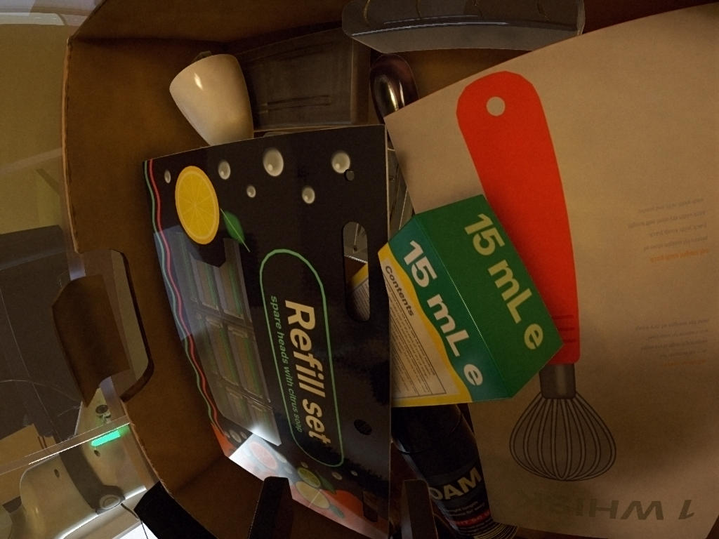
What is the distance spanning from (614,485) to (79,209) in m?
0.25

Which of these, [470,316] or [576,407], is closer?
[470,316]

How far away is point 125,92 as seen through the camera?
0.12 m

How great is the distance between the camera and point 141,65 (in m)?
0.12

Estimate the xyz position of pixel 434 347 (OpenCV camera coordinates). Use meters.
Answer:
(0.018, 0.019, 0.082)

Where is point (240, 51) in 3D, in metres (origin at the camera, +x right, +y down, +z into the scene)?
(-0.067, -0.123, 0.160)

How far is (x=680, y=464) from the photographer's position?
6.7 centimetres

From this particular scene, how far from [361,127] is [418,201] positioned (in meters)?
0.04

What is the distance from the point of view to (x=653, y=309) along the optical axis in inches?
2.71

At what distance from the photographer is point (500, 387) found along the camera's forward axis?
0.07 metres

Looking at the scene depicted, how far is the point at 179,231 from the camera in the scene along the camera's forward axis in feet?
0.45

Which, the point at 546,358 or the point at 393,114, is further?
the point at 393,114

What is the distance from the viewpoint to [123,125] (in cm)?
12.5

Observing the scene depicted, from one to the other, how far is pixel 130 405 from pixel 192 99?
0.537ft

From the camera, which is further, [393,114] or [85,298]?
[85,298]

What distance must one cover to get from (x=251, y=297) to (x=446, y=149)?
8.6cm

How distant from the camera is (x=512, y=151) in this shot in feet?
0.27
